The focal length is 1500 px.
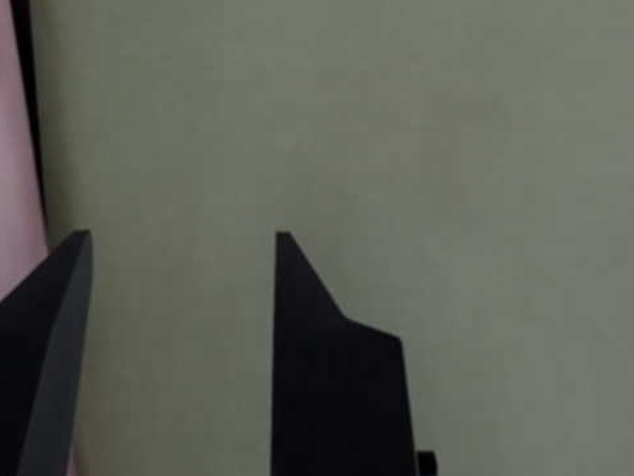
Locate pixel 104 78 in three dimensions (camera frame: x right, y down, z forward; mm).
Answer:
(-36, -27, 253)

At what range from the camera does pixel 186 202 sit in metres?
0.254

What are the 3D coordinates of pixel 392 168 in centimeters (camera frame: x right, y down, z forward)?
(1.3, -1.2, 25.6)

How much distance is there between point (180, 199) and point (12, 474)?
129 millimetres

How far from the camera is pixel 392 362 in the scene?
0.143 meters

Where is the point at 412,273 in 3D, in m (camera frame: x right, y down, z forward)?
(0.016, 0.006, 0.258)

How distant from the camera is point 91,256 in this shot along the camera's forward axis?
18.0 cm

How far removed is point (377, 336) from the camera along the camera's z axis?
0.481 ft

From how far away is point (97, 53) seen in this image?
0.252m

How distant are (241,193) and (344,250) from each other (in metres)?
0.020

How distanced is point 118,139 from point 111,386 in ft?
0.137

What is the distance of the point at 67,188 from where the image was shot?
25.5 cm

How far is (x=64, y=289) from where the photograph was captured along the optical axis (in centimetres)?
15.8

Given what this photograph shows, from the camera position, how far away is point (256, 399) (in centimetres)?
25.7

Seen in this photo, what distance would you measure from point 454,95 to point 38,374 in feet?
0.432

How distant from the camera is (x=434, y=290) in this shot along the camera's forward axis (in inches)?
10.18
